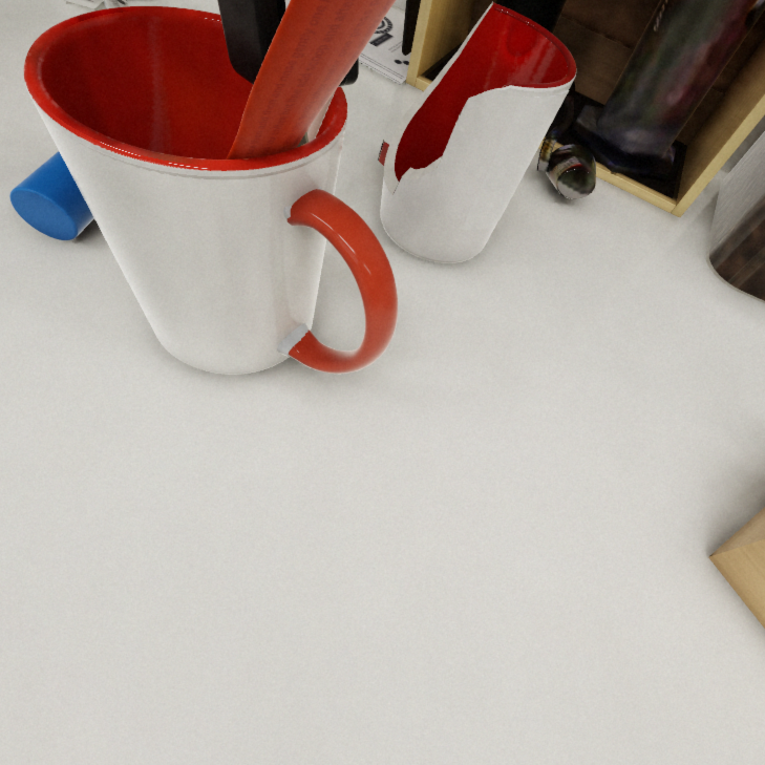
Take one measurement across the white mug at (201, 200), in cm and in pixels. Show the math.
Physical size: about 8.8 cm
Opposite edges: (110, 248), (346, 124)
Size in pixels = sqrt((346 - 110)^2 + (248 - 124)^2) = 267 px
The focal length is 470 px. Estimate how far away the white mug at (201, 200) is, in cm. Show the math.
Depth = focal length * physical size / size in pixels = 470 * 8.8 / 267 = 15.5 cm
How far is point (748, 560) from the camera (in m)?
0.21
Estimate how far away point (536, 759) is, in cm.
16.9
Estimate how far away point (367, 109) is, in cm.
37.2
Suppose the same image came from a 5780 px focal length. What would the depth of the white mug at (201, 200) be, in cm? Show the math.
Depth = focal length * physical size / size in pixels = 5780 * 8.8 / 267 = 190.5 cm
